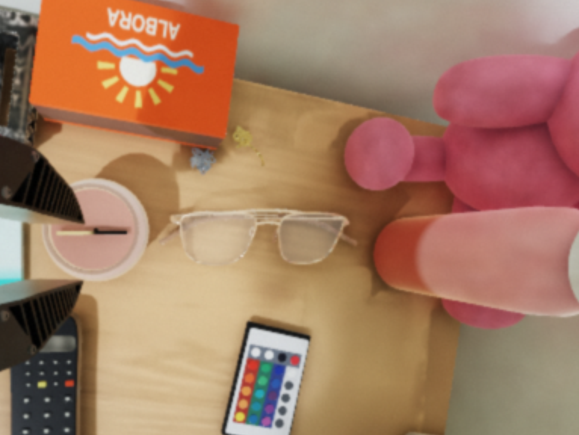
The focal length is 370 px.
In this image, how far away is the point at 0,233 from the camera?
225 mm

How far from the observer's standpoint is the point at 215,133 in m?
0.26

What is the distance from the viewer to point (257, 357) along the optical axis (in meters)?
0.29

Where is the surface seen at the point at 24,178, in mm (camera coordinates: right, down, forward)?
(-96, -14, 120)

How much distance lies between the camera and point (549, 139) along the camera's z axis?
272mm

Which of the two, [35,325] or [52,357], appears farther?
[52,357]

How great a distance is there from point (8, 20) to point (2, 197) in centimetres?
18.6

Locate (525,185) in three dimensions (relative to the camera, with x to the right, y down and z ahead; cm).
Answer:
(14.7, -1.9, 28.6)

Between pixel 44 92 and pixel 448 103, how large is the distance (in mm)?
252

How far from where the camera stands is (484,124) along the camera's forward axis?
0.27 metres

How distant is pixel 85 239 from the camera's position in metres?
0.22

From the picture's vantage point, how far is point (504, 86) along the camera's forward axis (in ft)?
0.84

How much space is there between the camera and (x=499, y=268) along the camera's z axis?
230mm

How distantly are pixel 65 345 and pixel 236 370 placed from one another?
0.13m

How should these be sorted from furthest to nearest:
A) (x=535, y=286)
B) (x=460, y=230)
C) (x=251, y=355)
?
1. (x=251, y=355)
2. (x=460, y=230)
3. (x=535, y=286)

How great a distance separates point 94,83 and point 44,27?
44 millimetres

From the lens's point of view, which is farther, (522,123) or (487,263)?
(522,123)
